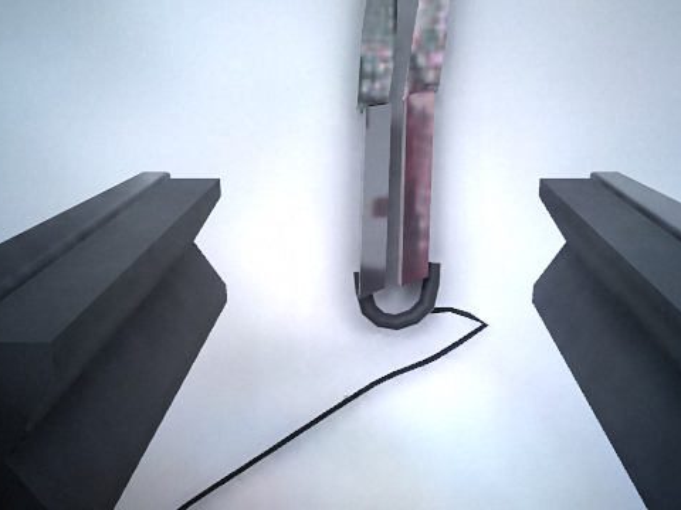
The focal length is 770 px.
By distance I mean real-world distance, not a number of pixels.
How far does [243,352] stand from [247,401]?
12 millimetres

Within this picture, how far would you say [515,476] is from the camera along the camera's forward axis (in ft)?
0.613

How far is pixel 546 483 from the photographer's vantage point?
0.186m

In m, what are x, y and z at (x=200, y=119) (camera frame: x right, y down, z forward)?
(-0.033, -0.032, 0.186)

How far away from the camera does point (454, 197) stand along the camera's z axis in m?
0.184

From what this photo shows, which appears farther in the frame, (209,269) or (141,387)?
(209,269)

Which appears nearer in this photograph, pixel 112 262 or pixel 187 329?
pixel 112 262

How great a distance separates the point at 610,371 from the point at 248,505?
0.130 m

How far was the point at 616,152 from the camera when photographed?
0.595 ft

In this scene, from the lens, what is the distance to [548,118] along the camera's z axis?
18.2cm

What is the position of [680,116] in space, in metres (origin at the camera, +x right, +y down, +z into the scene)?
(0.081, -0.033, 0.180)

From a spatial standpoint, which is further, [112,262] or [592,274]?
[592,274]

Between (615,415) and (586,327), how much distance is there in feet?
0.058

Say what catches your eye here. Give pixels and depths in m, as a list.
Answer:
- red thread snips [416, 223]: 0.175 m

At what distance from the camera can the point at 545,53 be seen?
0.593ft

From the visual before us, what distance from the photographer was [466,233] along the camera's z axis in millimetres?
184

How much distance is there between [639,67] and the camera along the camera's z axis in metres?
0.180
